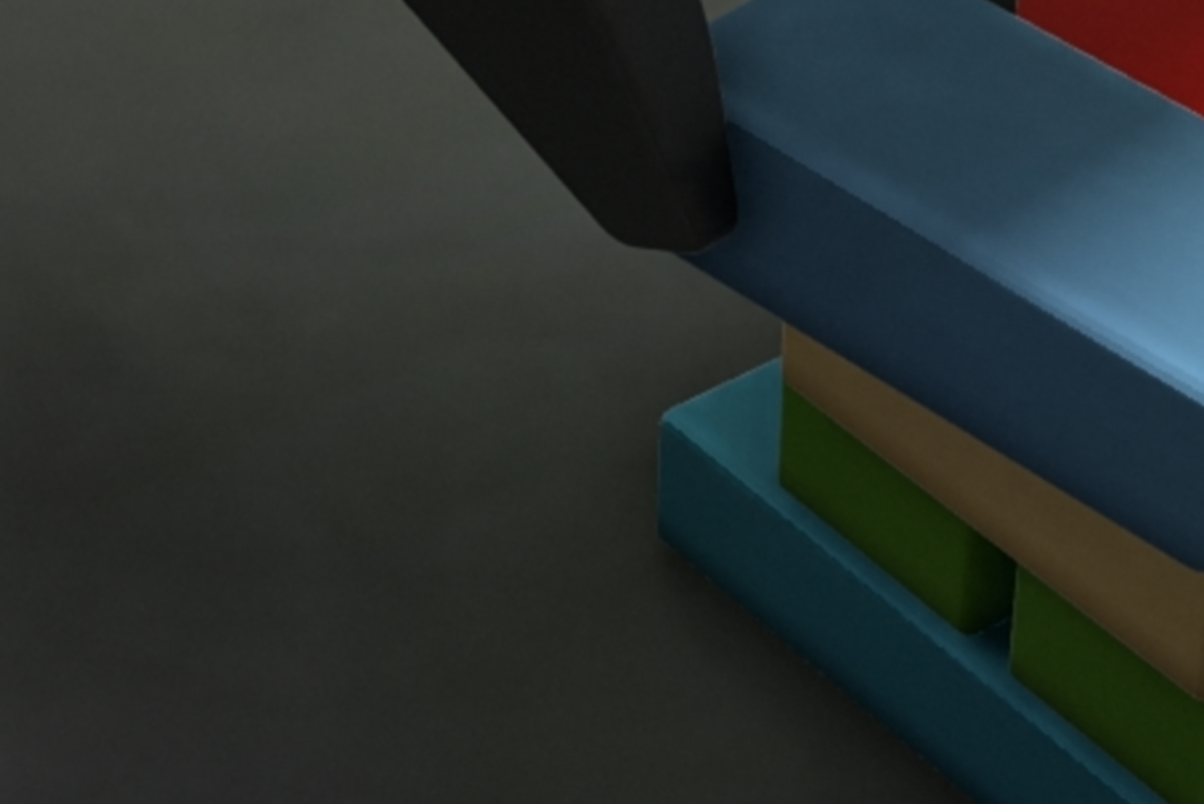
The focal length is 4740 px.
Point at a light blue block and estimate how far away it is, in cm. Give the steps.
Location: (879, 189)
Opposite edges: (954, 425), (1140, 83)
Size in pixels = √((1140 − 954)² + (425 − 83)²) = 389 px
Physical size ≈ 2.9 cm
Distance = focal length × physical size ÷ size in pixels = 4740 × 2.9 ÷ 389 = 35.3 cm
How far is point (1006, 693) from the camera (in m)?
0.416
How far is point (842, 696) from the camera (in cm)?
43.8
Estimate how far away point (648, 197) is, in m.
0.337
